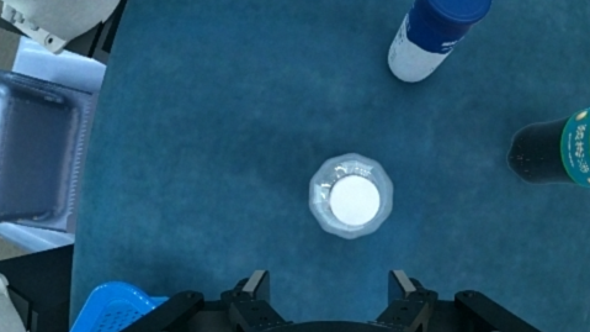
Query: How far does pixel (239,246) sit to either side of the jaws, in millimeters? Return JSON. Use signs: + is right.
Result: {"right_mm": -92}
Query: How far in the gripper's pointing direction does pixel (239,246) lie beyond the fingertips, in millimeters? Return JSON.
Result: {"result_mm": 196}
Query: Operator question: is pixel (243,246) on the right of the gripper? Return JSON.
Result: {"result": false}
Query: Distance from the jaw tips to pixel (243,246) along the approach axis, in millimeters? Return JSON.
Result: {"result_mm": 196}
